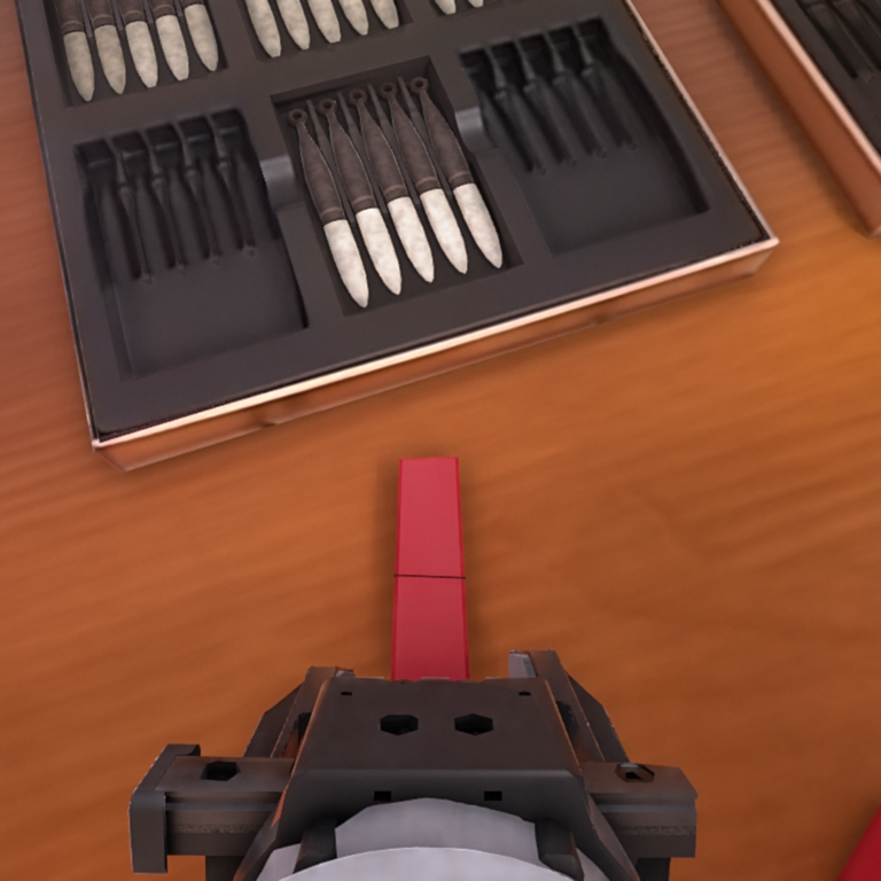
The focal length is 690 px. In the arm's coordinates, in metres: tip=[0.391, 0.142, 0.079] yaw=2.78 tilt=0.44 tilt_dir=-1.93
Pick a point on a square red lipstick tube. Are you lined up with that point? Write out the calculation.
Square red lipstick tube: pixel (428, 538)
Spot straight below the gripper: (431, 664)
Error right in the image ≈ -0.002 m
Error up in the image ≈ 0.033 m
Image right, in the arm's axes = (cos(yaw), sin(yaw)) = (cos(2.78), sin(2.78)) = (-0.935, 0.354)
Image up, in the arm's axes = (-sin(yaw), cos(yaw)) = (-0.354, -0.935)
Move = error right × image right + error up × image up = -0.002 × (-0.935, 0.354) + 0.033 × (-0.354, -0.935) = (-0.010, -0.032) m
Goal = tip + move = (0.391, 0.142) + (-0.010, -0.032) = (0.381, 0.110) m
Length of the move = √((-0.010)² + (-0.032)²) = 0.034 m
Lined up (within 0.02 m)? 0.034 ≥ 0.02, so no
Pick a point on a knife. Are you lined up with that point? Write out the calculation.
Knife: pixel (375, 147)
Spot straight below the gripper: (431, 664)
Error right in the image ≈ -0.020 m
Error up in the image ≈ 0.174 m
Image right, in the arm's axes = (cos(yaw), sin(yaw)) = (cos(2.78), sin(2.78)) = (-0.935, 0.354)
Image up, in the arm's axes = (-sin(yaw), cos(yaw)) = (-0.354, -0.935)
Move = error right × image right + error up × image up = -0.020 × (-0.935, 0.354) + 0.174 × (-0.354, -0.935) = (-0.043, -0.170) m
Goal = tip + move = (0.391, 0.142) + (-0.043, -0.170) = (0.348, -0.028) m
Length of the move = √((-0.043)² + (-0.170)²) = 0.175 m
Lined up (within 0.02 m)? 0.175 ≥ 0.02, so no
